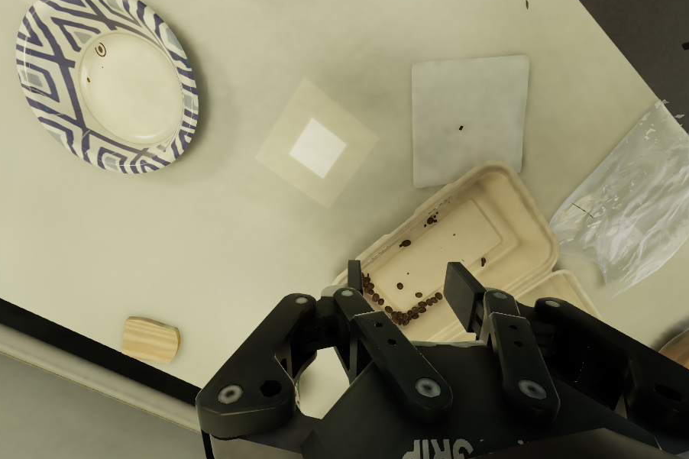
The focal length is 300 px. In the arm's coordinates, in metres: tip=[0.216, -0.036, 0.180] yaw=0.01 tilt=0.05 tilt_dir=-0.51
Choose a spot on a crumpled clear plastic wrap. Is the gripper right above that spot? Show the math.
Crumpled clear plastic wrap: pixel (651, 169)
Where the gripper would land: (365, 202)
Error right in the picture ≈ 0.312 m
Error up in the picture ≈ 0.046 m
Picture right, in the arm's axes = (cos(yaw), sin(yaw)) = (cos(0.01), sin(0.01)) = (1.000, 0.010)
Picture up, in the arm's axes = (-sin(yaw), cos(yaw)) = (-0.010, 1.000)
Move = error right * picture right + error up * picture up = 0.312 * (1.000, 0.010) + 0.046 * (-0.010, 1.000) = (0.312, 0.049) m
Target = tip + move = (0.216, -0.036) + (0.312, 0.049) = (0.528, 0.013) m
Distance to move = sqrt(0.312^2 + 0.049^2) = 0.316 m
Lined up (within 0.02 m)? 0.316 >= 0.02, so no
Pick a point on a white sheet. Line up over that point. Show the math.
White sheet: pixel (451, 95)
Where the gripper would land: (365, 202)
Error right in the picture ≈ 0.087 m
Error up in the picture ≈ 0.116 m
Picture right, in the arm's axes = (cos(yaw), sin(yaw)) = (cos(0.01), sin(0.01)) = (1.000, 0.010)
Picture up, in the arm's axes = (-sin(yaw), cos(yaw)) = (-0.010, 1.000)
Move = error right * picture right + error up * picture up = 0.087 * (1.000, 0.010) + 0.116 * (-0.010, 1.000) = (0.086, 0.117) m
Target = tip + move = (0.216, -0.036) + (0.086, 0.117) = (0.302, 0.081) m
Distance to move = sqrt(0.086^2 + 0.117^2) = 0.145 m
Lined up to begin with (within 0.02 m)? 0.145 >= 0.02, so no
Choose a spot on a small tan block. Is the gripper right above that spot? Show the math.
Small tan block: pixel (147, 345)
Where the gripper would land: (365, 202)
Error right in the picture ≈ -0.288 m
Error up in the picture ≈ -0.196 m
Picture right, in the arm's axes = (cos(yaw), sin(yaw)) = (cos(0.01), sin(0.01)) = (1.000, 0.010)
Picture up, in the arm's axes = (-sin(yaw), cos(yaw)) = (-0.010, 1.000)
Move = error right * picture right + error up * picture up = -0.288 * (1.000, 0.010) + (-0.196) * (-0.010, 1.000) = (-0.286, -0.199) m
Target = tip + move = (0.216, -0.036) + (-0.286, -0.199) = (-0.070, -0.235) m
Distance to move = sqrt((-0.286)^2 + (-0.199)^2) = 0.348 m
Lined up (within 0.02 m)? 0.348 >= 0.02, so no
